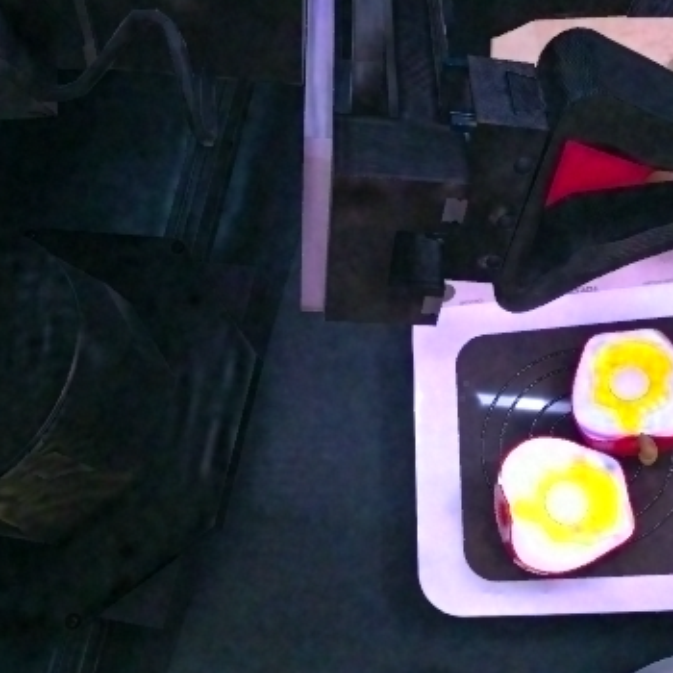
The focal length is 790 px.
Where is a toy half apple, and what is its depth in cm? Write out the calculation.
Location: (583, 497)
Edge pixels: (547, 436), (577, 569)
Span in pixels = √((577 - 547)² + (569 - 436)²) = 136 px
Real span ≈ 5.3 cm
Depth = focal length × real span / span in pixels = 790 × 5.3 / 136 = 30.8 cm
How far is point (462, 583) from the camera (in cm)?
33.5
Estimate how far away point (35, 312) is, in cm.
32.6
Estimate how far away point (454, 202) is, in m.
0.128
